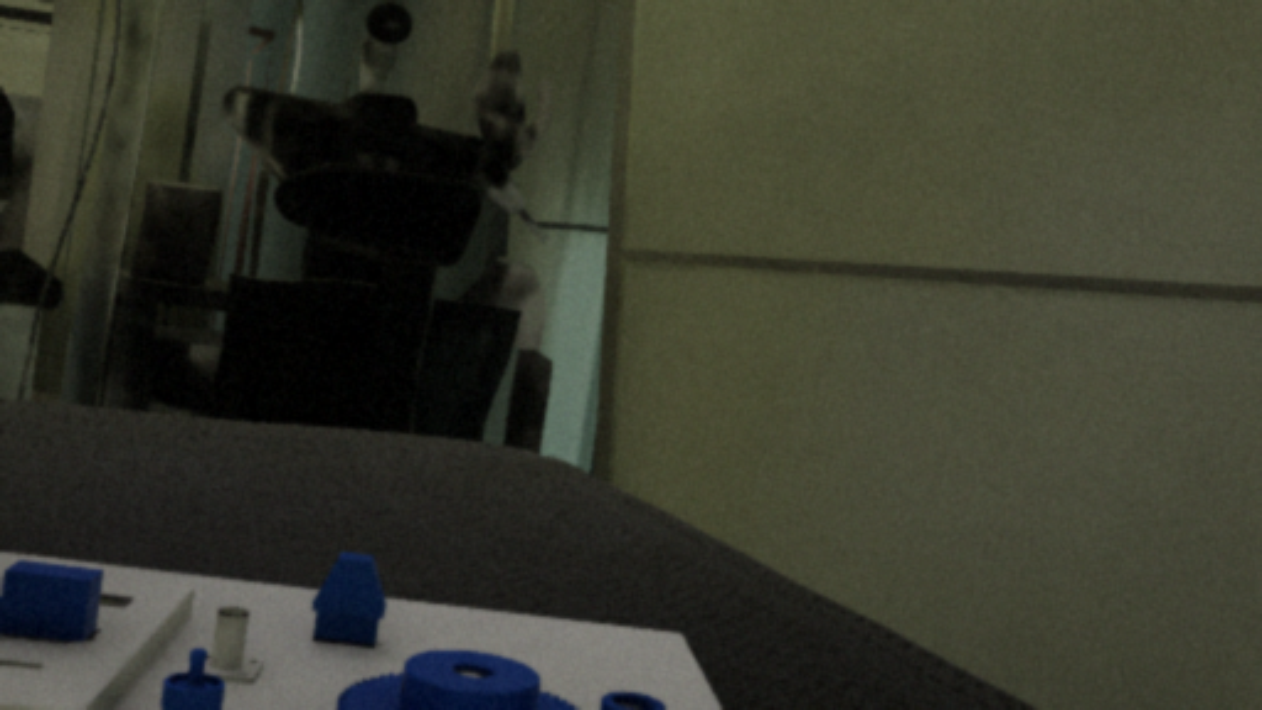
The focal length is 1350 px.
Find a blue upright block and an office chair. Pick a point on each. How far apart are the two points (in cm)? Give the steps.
Blue upright block: pixel (346, 590), depth: about 40.5 cm
Office chair: pixel (427, 346), depth: about 210.4 cm
Difference in the image plane: about 24.6 cm
Depth difference = 210.4 - 40.5 = 169.9 cm
Total distance = sqrt(difference in the image plane^2 + depth difference^2) = sqrt(24.6^2 + 169.9^2) = 171.7 cm
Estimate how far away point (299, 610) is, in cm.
43.8
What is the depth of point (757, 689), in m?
0.447
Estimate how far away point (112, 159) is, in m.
1.752
